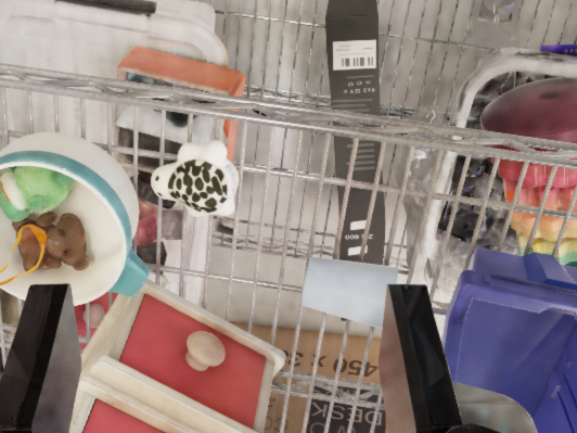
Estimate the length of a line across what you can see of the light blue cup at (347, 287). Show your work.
Real size: about 4.3 cm
Edge pixels: (340, 316), (355, 261)
Apparent size = sqrt((355 - 340)^2 + (316 - 261)^2) = 57 px
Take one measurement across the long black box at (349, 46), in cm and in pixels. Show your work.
Real size: about 6.3 cm
Edge pixels: (326, 47), (378, 46)
Apparent size = sqrt((378 - 326)^2 + (47 - 46)^2) = 52 px
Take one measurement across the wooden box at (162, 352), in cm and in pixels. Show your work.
Real size: about 16.2 cm
Edge pixels: (101, 321), (267, 408)
Apparent size = sqrt((267 - 101)^2 + (408 - 321)^2) = 187 px
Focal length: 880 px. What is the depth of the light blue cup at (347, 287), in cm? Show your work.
Distance = focal length * real size / apparent size = 880 * 4.3 / 57 = 66.4 cm
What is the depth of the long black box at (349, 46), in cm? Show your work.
Distance = focal length * real size / apparent size = 880 * 6.3 / 52 = 106.6 cm
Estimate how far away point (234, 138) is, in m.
1.08
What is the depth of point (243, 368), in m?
0.72
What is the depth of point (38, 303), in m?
0.16
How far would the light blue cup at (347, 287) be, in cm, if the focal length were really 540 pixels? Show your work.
Distance = focal length * real size / apparent size = 540 * 4.3 / 57 = 40.7 cm
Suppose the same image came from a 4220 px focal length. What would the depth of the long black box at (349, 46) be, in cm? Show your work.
Distance = focal length * real size / apparent size = 4220 * 6.3 / 52 = 511.3 cm
